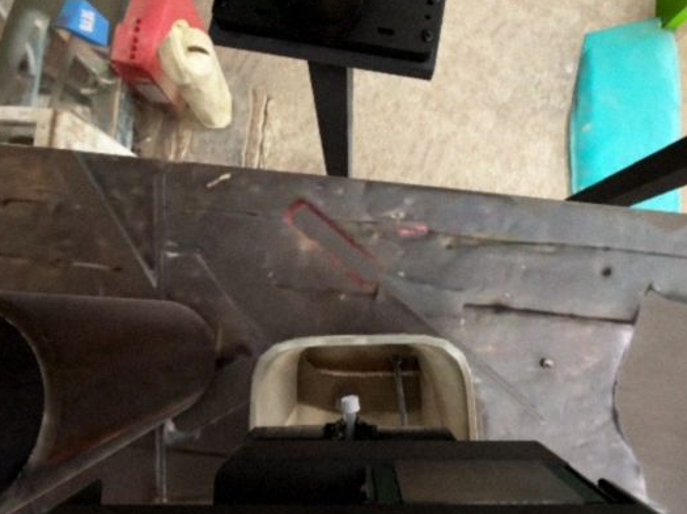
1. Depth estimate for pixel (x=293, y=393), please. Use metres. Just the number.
0.21
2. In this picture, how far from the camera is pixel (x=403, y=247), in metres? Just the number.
0.24
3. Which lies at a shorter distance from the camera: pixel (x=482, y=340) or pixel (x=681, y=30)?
pixel (x=482, y=340)
